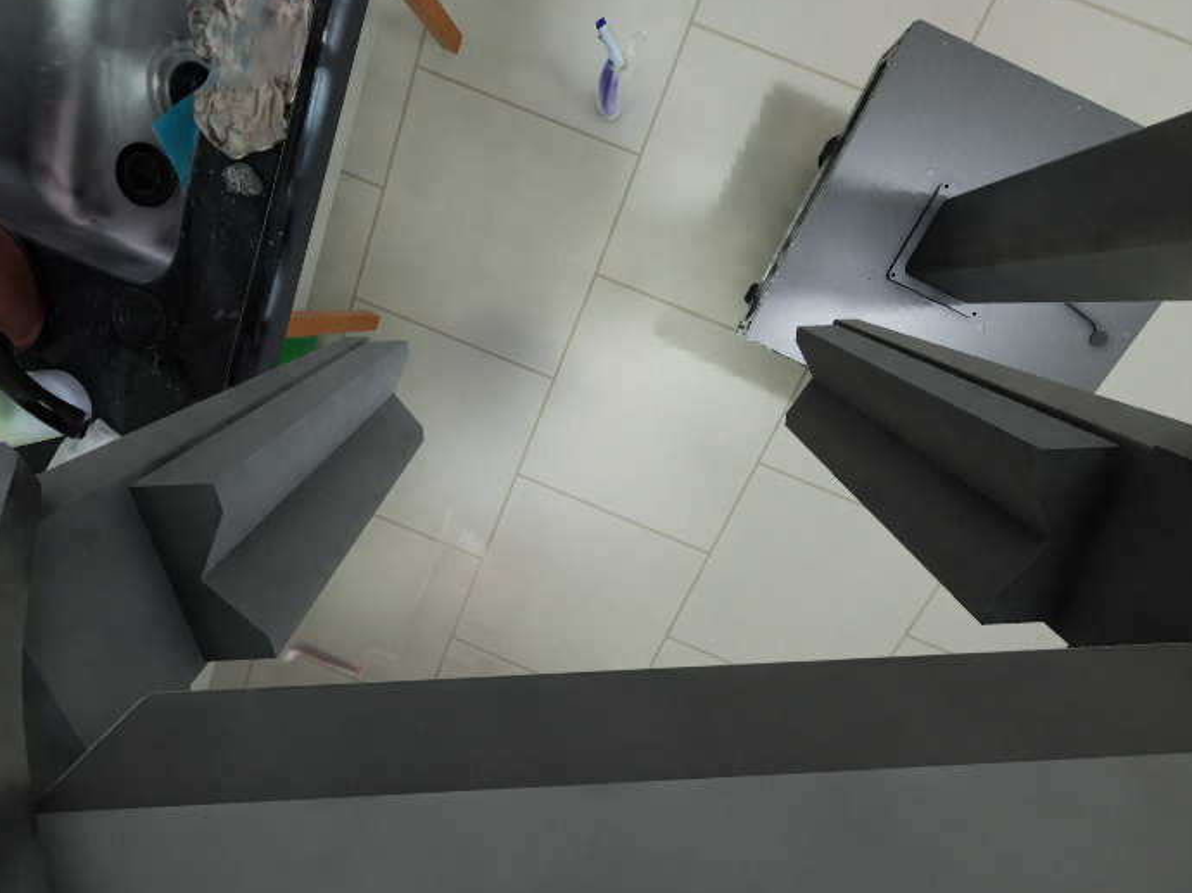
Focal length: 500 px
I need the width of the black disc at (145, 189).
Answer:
~0.081 metres.
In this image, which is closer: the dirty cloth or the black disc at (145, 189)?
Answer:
The dirty cloth.
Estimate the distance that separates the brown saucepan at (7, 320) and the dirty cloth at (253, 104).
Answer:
~0.360 metres.
